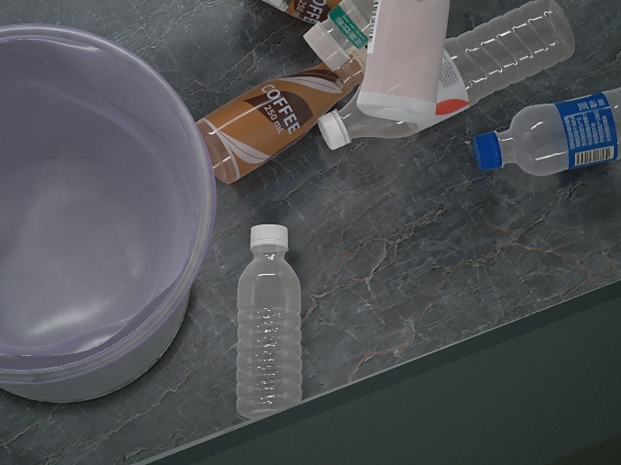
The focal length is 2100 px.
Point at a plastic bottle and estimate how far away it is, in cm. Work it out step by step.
Position in the image: (595, 124)
Opposite edges: (555, 102), (569, 169)
Apparent size = sqrt((569 - 555)^2 + (169 - 102)^2) = 68 px
True size: about 5.7 cm
Distance from the camera = focal length * true size / apparent size = 2100 * 5.7 / 68 = 176.0 cm
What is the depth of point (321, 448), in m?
0.924
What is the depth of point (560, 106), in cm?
174.8
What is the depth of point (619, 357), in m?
1.067
